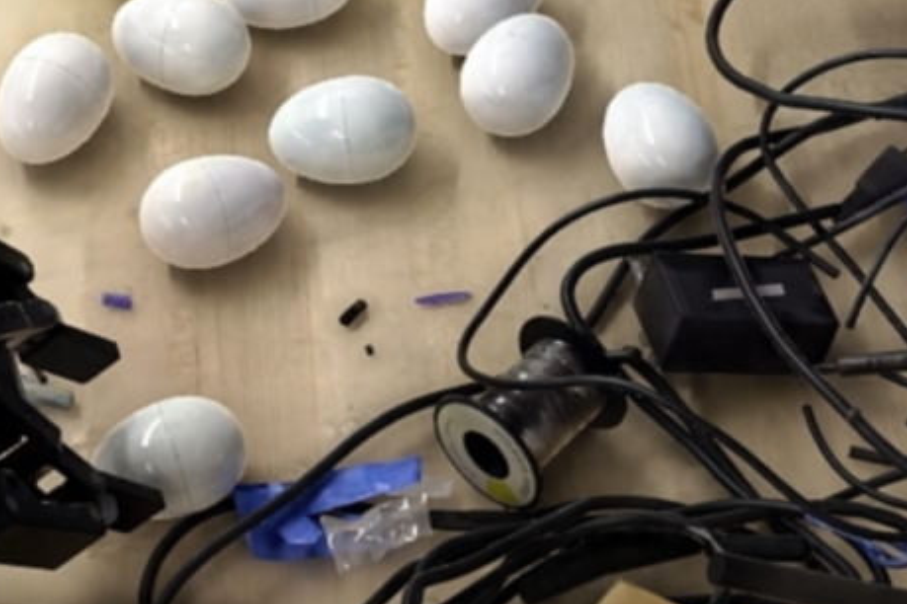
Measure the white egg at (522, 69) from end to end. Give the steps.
True span ≈ 5.6 cm
Opposite edges: (474, 119), (563, 29)
Span in pixels = √((563 − 474)² + (119 − 29)²) = 127 px
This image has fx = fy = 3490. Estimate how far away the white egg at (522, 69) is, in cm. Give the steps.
Depth = focal length × true span / span in pixels = 3490 × 5.6 / 127 = 153.9 cm
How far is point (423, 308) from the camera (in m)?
1.441
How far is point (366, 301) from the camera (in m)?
1.443
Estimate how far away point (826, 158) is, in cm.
150.0
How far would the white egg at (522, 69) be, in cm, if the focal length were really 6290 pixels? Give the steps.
Depth = focal length × true span / span in pixels = 6290 × 5.6 / 127 = 277.4 cm
